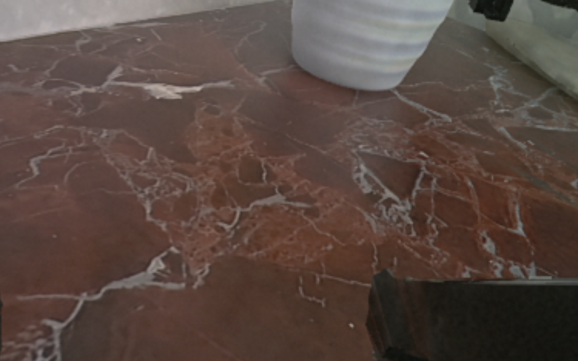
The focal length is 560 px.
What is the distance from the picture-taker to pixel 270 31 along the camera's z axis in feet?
1.586

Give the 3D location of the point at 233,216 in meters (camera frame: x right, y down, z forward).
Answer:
(-0.026, 0.017, 0.256)

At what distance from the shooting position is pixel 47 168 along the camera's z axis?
0.249 metres

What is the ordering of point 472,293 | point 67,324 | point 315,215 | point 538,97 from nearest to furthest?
point 472,293 < point 67,324 < point 315,215 < point 538,97

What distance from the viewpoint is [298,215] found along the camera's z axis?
0.887 ft

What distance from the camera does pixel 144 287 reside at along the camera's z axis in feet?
0.676

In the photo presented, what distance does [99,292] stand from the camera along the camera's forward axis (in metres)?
0.198

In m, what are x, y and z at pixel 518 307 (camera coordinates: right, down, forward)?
(0.020, 0.011, 0.051)

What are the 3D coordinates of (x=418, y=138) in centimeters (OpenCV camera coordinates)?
(8.3, -2.8, 37.6)

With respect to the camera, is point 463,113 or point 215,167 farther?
point 463,113

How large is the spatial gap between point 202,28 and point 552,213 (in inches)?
11.20

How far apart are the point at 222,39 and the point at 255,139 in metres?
0.153

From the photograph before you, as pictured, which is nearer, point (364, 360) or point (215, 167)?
point (364, 360)

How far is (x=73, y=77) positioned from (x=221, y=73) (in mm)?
103

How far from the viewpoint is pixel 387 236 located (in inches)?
10.80

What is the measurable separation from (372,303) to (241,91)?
0.293m

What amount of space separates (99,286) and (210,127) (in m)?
0.141

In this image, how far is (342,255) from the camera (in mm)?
254

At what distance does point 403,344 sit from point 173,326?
0.434 ft

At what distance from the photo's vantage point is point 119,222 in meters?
0.232

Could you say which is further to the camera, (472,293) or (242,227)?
(242,227)

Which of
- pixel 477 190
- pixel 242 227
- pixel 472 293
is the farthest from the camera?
pixel 477 190

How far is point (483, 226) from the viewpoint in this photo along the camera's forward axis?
30.4 centimetres
